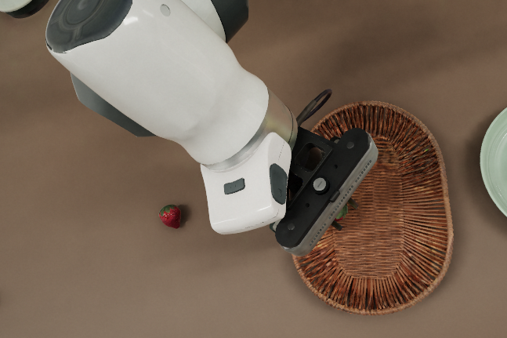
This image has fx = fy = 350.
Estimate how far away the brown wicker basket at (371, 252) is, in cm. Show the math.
Actual size: about 28.0 cm
Edge pixels: (362, 315), (394, 105)
Size in pixels = sqrt((394 - 362)^2 + (315 - 105)^2) = 212 px
Distance = focal length * actual size / size in pixels = 350 * 28.0 / 212 = 46.2 cm
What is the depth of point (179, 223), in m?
0.542
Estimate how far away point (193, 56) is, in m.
0.219
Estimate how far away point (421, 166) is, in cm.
48.6
